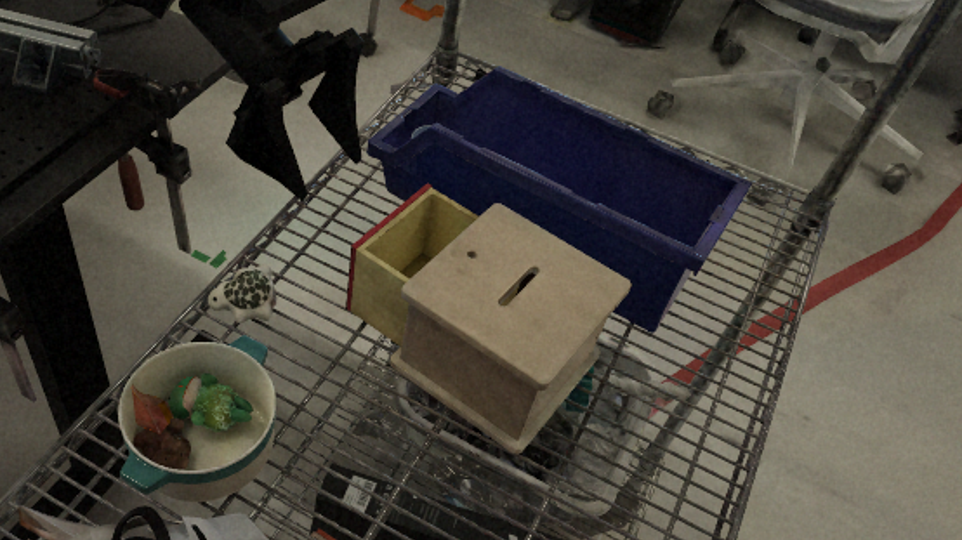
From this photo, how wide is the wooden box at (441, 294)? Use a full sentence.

The span of the wooden box at (441, 294) from edge to edge is 24.6 cm.

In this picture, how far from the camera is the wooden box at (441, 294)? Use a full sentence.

By my estimate, the wooden box at (441, 294) is 73.7 cm from the camera.

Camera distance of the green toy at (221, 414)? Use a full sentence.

The range from the camera to the green toy at (221, 414) is 73.3 cm.

